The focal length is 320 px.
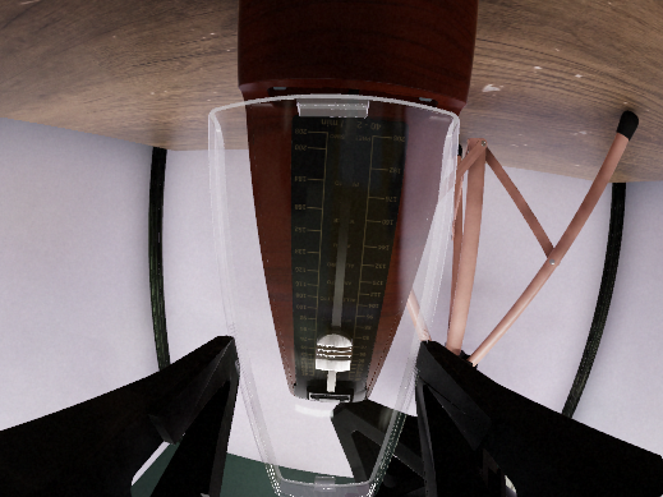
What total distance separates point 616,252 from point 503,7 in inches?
32.18

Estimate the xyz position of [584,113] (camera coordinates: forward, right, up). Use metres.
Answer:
(0.208, 0.234, 0.120)

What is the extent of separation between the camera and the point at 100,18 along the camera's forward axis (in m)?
0.115

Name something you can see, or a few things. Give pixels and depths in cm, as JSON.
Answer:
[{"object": "pink tripod music stand", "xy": [466, 268], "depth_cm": 31.6}, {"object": "clear metronome cover", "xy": [357, 212], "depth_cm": 7.9}]

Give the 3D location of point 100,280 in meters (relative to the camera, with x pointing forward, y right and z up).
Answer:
(0.588, -0.522, -0.081)

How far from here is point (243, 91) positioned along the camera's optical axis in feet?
0.321

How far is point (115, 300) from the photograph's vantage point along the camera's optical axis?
2.104ft

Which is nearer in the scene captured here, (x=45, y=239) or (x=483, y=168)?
(x=483, y=168)

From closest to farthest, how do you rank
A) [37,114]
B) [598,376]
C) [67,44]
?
[67,44]
[37,114]
[598,376]

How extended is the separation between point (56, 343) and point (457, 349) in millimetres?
710

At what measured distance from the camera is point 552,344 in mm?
670

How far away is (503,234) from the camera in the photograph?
2.138 ft

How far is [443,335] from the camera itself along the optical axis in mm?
708

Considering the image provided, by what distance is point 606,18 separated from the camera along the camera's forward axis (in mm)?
81

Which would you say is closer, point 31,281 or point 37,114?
point 37,114

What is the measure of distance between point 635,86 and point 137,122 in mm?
578

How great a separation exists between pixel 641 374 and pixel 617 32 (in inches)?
30.19

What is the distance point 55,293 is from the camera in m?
0.458
